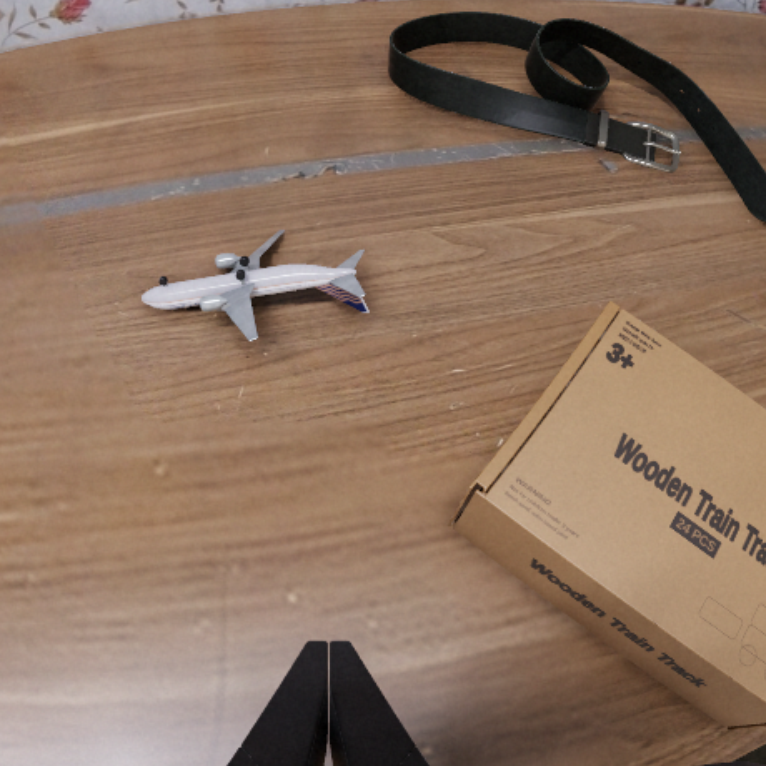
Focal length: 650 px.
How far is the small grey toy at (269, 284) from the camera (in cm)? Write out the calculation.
Physical size ≈ 12.5 cm
Endpoints: (167, 309), (356, 263)
Apparent size = √((356 − 167)² + (309 − 263)²) = 195 px
Depth = focal length × physical size / apparent size = 650 × 12.5 / 195 = 41.7 cm
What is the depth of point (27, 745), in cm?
25.6
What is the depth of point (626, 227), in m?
0.466
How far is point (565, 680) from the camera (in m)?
0.281
